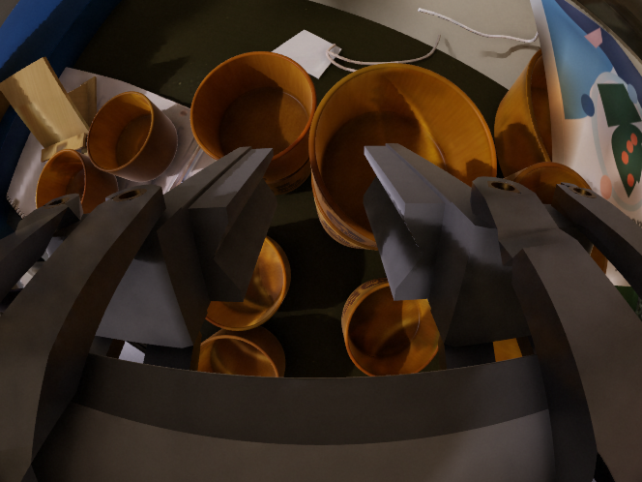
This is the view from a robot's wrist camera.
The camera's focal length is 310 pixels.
The actual distance between the brown wooden cup located at (133,135) and point (604,180) is close to 18.6 inches.
The distance from the camera to the brown wooden cup located at (133,135) comes out to 11.0 inches.
Along the camera's viewing axis, point (436,100) is 5.6 inches out.
Depth-wise, of point (333,169) and point (10,192), the nearer is point (333,169).
